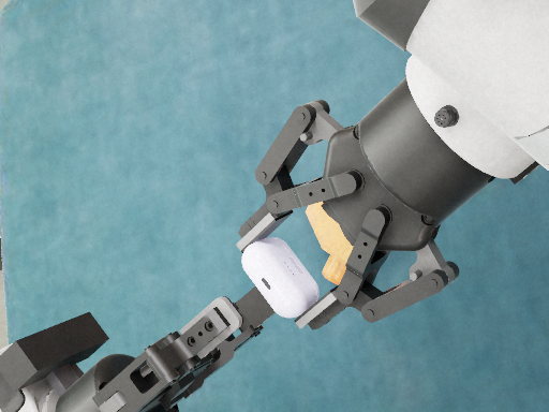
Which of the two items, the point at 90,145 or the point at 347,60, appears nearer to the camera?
the point at 347,60

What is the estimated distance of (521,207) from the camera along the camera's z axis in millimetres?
844

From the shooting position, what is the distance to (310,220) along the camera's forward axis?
0.918m

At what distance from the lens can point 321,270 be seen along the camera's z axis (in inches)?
37.03

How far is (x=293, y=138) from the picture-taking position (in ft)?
2.202

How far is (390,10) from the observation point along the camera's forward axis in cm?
45.8

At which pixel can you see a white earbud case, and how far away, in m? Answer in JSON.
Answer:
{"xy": [277, 276], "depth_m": 0.694}

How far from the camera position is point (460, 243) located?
86.9cm

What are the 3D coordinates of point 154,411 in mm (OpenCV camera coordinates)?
(-81, 139, 764)

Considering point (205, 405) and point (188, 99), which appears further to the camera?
point (188, 99)

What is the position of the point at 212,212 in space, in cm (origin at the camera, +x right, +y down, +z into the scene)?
(-5.6, 0.6, 102.1)

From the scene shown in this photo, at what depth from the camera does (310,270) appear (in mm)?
947

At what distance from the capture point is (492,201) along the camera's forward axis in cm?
85.9

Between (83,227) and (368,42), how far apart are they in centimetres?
35.2

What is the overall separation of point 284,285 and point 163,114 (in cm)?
42.5

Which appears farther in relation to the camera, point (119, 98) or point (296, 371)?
point (119, 98)

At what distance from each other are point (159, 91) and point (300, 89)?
16.8 centimetres

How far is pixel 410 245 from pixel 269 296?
0.098 metres
